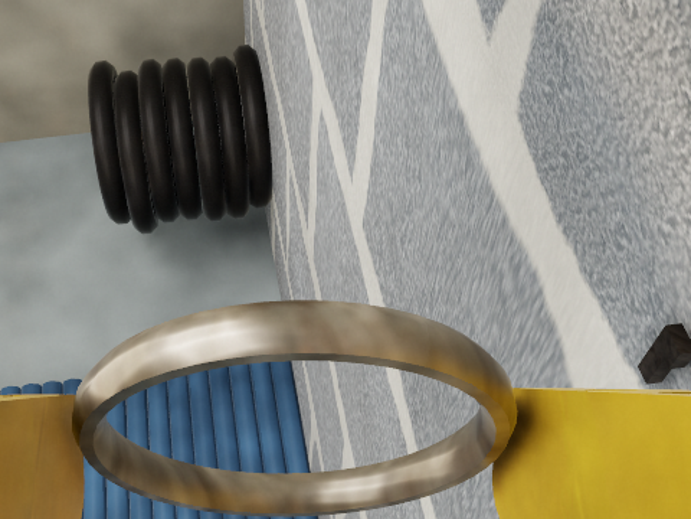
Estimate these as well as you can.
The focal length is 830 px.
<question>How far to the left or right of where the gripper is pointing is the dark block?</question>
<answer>Right by 22.6 centimeters</answer>
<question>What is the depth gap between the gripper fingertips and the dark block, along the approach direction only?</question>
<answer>Approximately 32.7 centimeters</answer>
